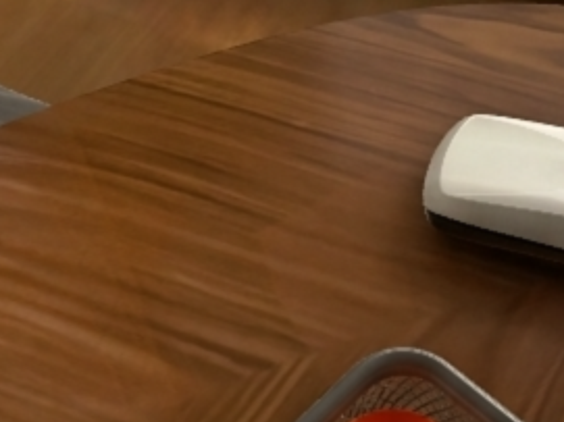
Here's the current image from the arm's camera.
(1) Check which of the surface at (36, 65) and the surface at (458, 314) is farther from the camera.
Solution: the surface at (36, 65)
(2) Check which of the surface at (286, 348) and the surface at (398, 7) is farther from the camera.
Solution: the surface at (398, 7)
(3) Find out if the surface at (361, 173) is farther than 30 centimetres from the camera
Answer yes or no.
Solution: yes
(4) Give me the depth of the surface at (537, 304). No need to be exact.
Solution: 38 centimetres
(5) If I'm looking through this camera, how far away is the surface at (554, 308)? No need to be exact.
Solution: 37 centimetres
(6) Measure the straight-line distance from the surface at (554, 308) to the surface at (458, 314). No need to be exact.
Solution: 4 centimetres
